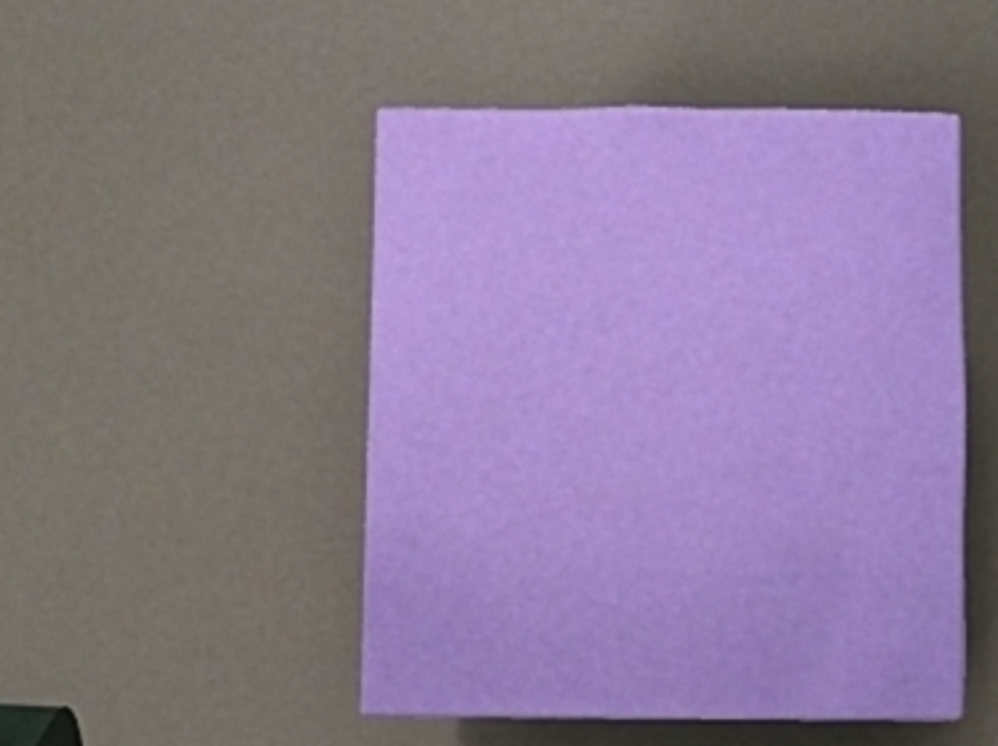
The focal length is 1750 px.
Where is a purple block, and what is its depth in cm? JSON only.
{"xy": [745, 316], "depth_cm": 17.8}
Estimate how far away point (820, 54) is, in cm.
24.1
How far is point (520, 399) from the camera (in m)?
0.18
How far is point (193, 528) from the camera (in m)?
0.23
